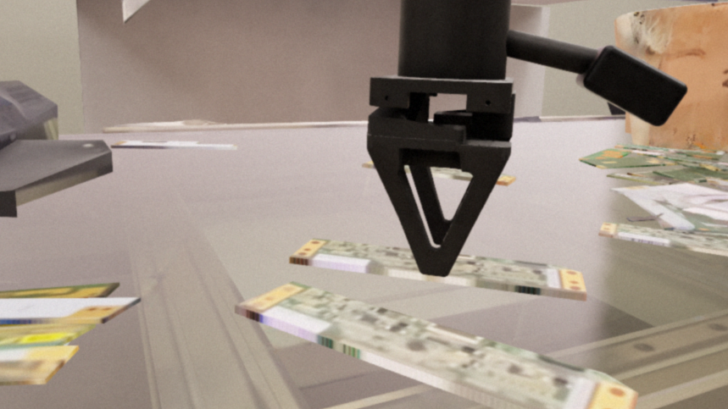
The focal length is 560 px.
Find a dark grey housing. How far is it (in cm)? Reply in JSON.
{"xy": [19, 174], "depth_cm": 45.8}
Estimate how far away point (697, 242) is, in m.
0.372
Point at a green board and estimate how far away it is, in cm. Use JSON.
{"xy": [473, 268], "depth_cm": 30.7}
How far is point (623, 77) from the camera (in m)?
0.259
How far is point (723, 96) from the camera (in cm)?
76.4
